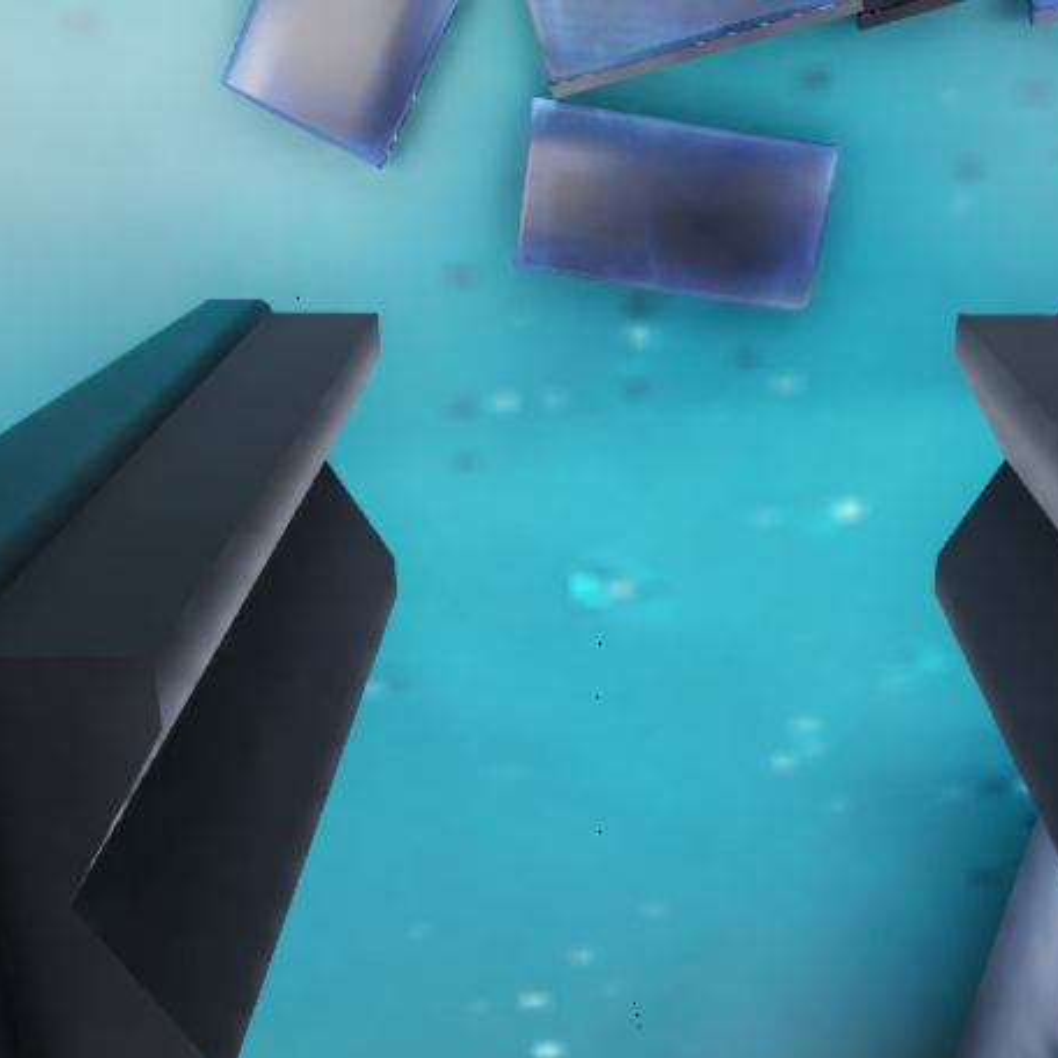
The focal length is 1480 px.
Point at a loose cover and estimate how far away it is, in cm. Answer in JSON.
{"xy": [713, 212], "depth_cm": 13.3}
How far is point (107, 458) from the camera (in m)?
0.072
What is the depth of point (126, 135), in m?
0.132
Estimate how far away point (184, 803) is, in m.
0.068
